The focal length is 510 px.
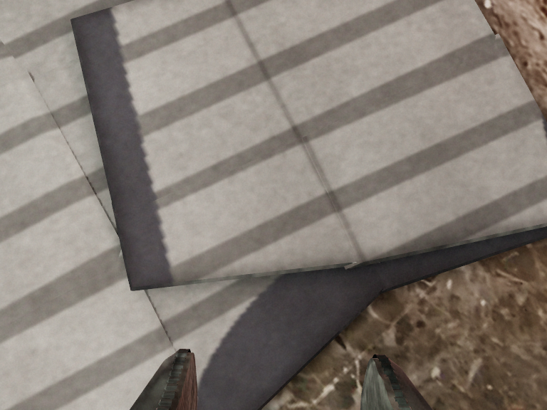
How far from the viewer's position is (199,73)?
0.580ft

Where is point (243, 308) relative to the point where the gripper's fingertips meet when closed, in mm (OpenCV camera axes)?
(-11, 2, 69)

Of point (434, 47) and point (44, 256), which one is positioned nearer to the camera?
point (44, 256)

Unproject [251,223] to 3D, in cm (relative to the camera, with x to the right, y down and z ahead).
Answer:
(-0.7, 0.6, 17.0)

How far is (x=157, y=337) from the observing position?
0.16 m

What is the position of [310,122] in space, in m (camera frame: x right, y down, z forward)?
(0.013, -0.028, 0.177)

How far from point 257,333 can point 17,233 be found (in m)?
0.08

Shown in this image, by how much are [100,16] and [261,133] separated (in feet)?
0.23

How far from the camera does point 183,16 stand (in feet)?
0.59

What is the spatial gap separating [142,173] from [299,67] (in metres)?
0.07

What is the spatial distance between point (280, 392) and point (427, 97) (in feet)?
0.37

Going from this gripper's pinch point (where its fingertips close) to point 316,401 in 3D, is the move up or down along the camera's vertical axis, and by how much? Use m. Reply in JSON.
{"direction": "down", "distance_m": 0.033}

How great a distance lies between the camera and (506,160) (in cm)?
18.0

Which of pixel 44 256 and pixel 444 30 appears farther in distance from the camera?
pixel 444 30

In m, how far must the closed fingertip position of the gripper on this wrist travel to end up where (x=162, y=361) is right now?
0.07

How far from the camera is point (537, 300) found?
182 millimetres

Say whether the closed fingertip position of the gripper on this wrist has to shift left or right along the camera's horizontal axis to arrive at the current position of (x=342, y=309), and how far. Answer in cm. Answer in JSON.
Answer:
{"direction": "right", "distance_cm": 2.2}

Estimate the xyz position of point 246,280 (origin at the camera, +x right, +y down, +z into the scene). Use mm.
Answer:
(-9, 25, 171)

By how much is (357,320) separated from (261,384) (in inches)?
1.53

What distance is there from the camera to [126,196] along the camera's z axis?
168 millimetres

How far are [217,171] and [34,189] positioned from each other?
6.0 cm

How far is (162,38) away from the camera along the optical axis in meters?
0.18

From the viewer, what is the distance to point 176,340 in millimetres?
166

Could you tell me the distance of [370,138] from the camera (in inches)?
6.99
